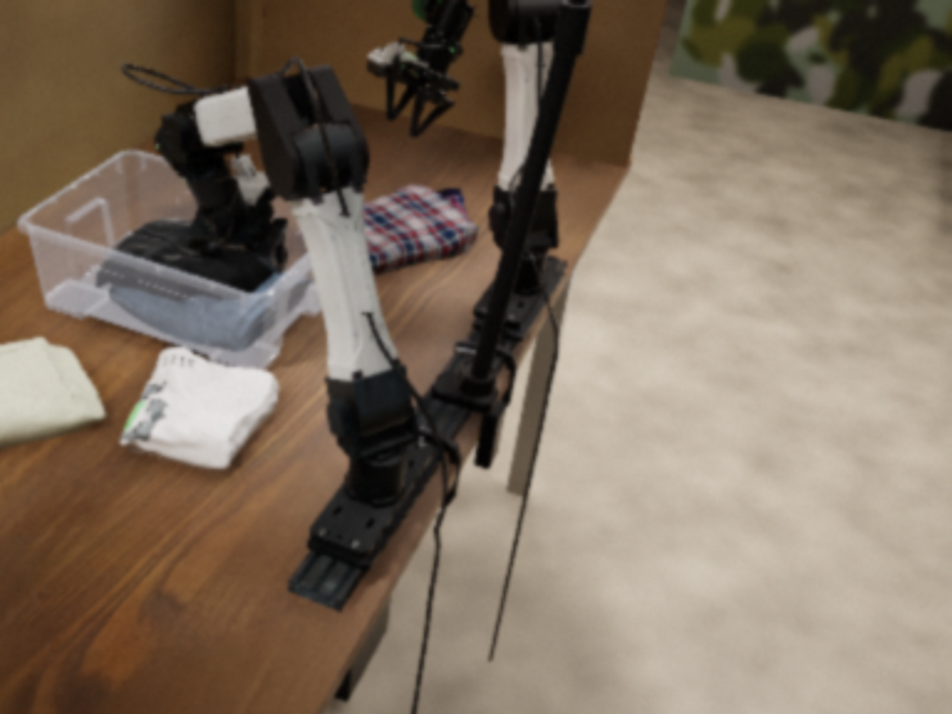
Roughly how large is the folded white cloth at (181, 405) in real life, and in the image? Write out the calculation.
Physical size ≈ 14.9 cm
Opposite edges: (141, 394), (257, 428)
Size in the image = sqrt((257 - 141)^2 + (428 - 394)^2) = 121 px
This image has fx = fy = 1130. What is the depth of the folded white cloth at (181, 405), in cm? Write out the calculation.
Distance = focal length * physical size / size in the image = 1130 * 14.9 / 121 = 139.1 cm
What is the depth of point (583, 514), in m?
2.406
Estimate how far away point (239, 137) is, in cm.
125.9
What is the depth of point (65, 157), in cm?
184.4
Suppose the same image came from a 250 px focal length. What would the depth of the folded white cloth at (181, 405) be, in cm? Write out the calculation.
Distance = focal length * physical size / size in the image = 250 * 14.9 / 121 = 30.8 cm
